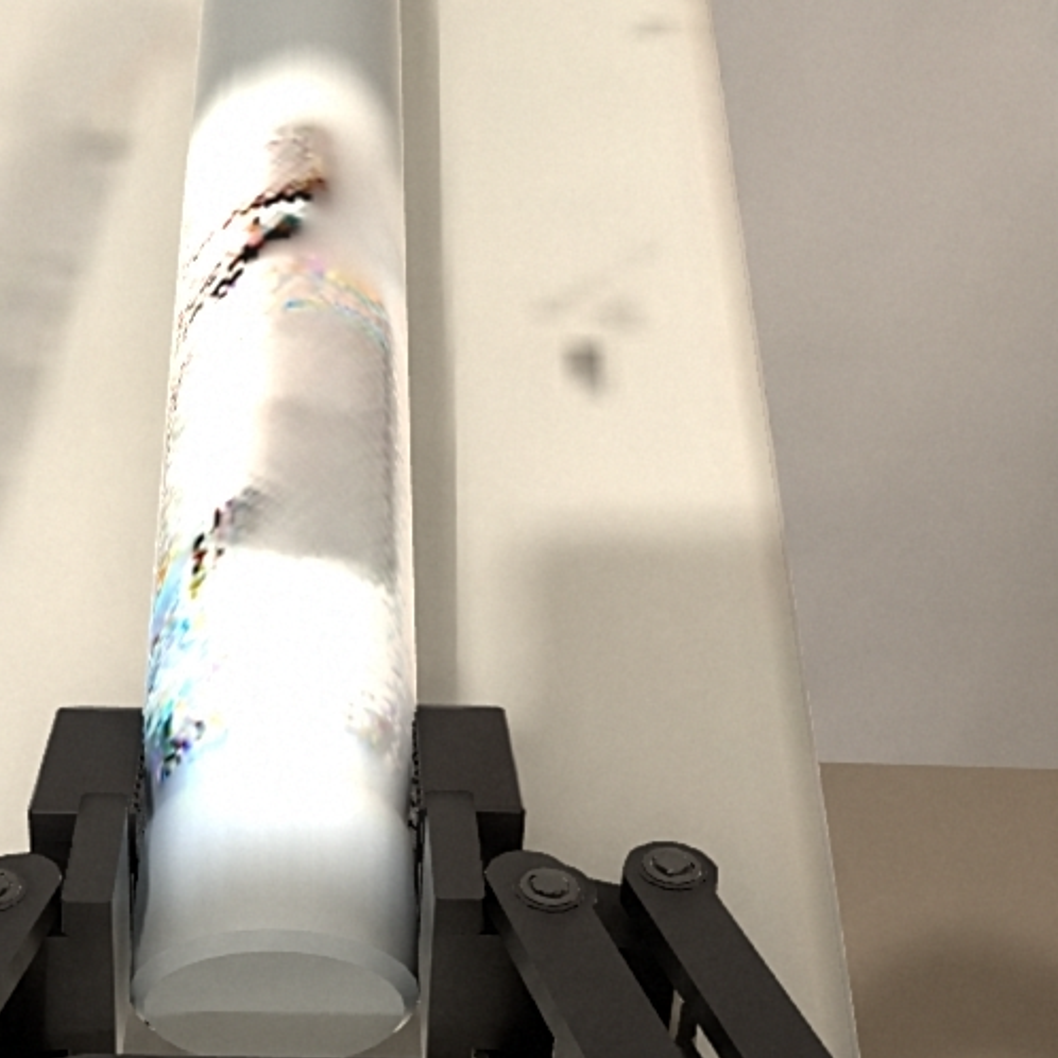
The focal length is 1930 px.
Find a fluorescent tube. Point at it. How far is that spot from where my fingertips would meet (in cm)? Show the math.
Where the fingertips would meet: at (280, 758), depth ≈ 18.0 cm
Fluorescent tube: at (309, 103), depth ≈ 21.0 cm
Forward = object depth − fingertip depth = 21.0 − 18.0 = 3.0 cm
Right of the fingertips ≈ 0.2 cm
Down from the fingertips ≈ -6.7 cm
Straight-line distance = √(forward² + right² + down²) = √(3.0² + 0.2² + (-6.7)²) = 7.3 cm
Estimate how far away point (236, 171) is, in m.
0.205
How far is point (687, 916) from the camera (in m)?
0.146
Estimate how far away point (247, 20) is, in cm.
22.2
